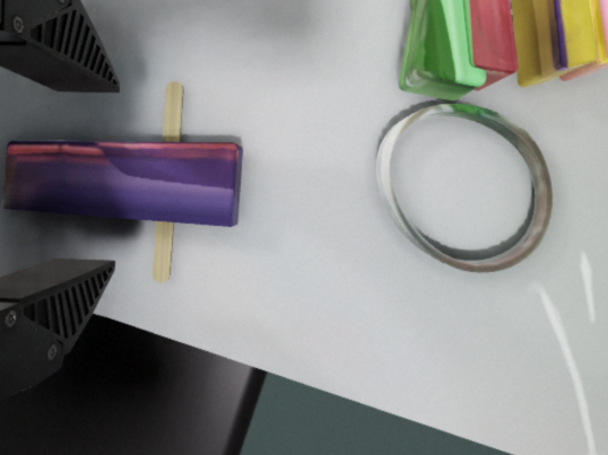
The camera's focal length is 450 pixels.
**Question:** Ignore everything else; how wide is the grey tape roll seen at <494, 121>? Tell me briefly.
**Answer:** Measured across, the grey tape roll seen at <494, 121> comes to 87 millimetres.

